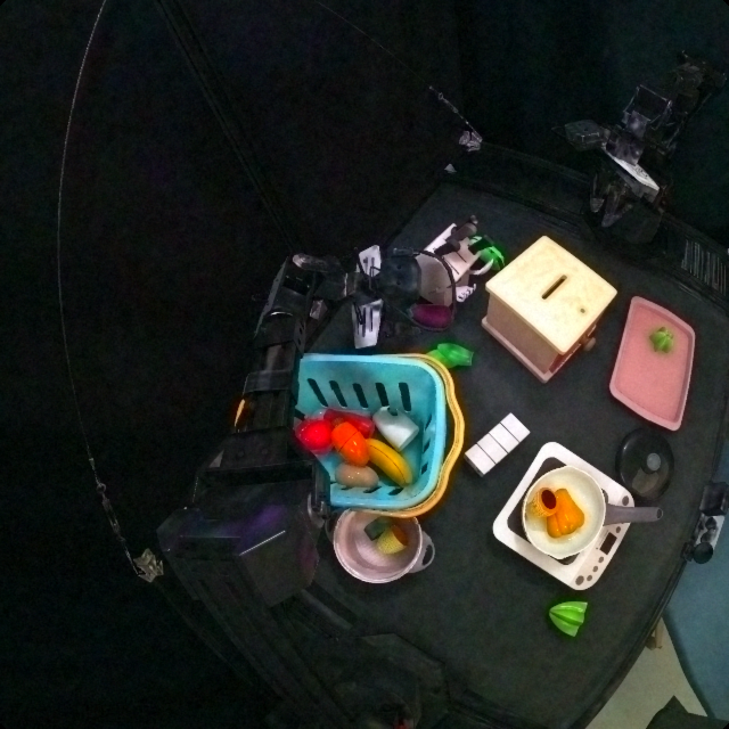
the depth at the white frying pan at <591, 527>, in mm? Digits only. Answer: 355
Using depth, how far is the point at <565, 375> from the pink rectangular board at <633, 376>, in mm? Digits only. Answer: 128
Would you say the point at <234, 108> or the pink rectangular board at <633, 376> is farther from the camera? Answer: pink rectangular board at <633, 376>
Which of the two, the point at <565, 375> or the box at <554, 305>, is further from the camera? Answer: point at <565, 375>
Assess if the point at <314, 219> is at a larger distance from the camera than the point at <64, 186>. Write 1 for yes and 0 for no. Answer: 1
